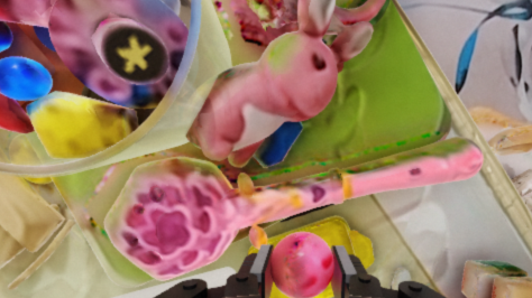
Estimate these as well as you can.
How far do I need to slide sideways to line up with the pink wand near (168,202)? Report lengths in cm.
9.0 to the left
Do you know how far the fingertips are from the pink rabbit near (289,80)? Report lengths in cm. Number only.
10.1
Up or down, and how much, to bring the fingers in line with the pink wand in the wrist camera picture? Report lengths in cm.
2.8 up
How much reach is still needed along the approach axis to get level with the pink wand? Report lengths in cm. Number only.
4.1
